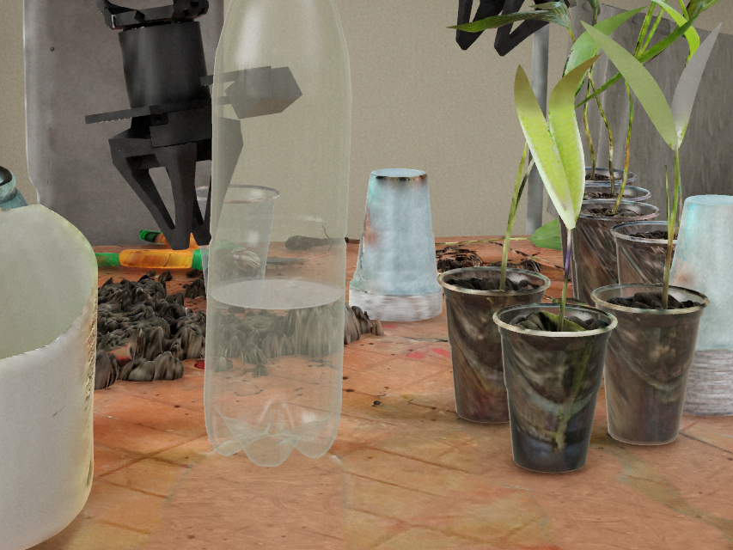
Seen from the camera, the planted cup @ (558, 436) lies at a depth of 1087 millimetres.
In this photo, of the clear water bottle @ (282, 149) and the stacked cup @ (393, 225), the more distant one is the stacked cup.
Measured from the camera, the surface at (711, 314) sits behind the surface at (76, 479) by 221 millimetres.
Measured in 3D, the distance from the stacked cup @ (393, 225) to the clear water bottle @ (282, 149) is 395 millimetres.
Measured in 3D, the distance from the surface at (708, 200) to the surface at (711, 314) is 75 millimetres.
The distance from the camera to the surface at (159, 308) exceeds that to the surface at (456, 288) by 242 millimetres.
